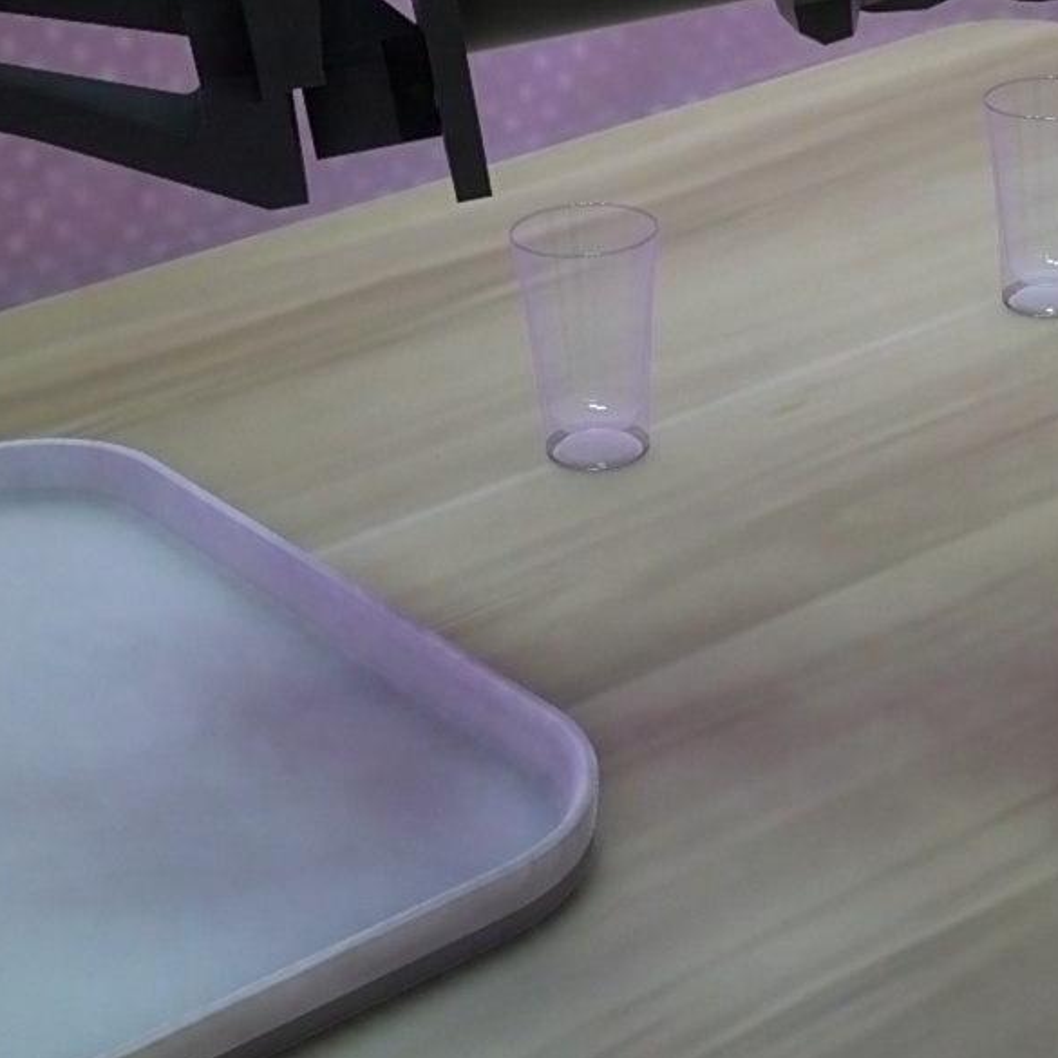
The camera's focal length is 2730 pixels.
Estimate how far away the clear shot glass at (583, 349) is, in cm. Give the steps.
True size ≈ 6.1 cm
Opposite edges: (583, 203), (583, 470)
Apparent size = 470 - 203 = 267 px
Depth = focal length × true size / apparent size = 2730 × 6.1 / 267 = 62.4 cm
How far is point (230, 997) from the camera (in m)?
0.418
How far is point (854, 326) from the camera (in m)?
0.686
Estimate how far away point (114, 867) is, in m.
0.476
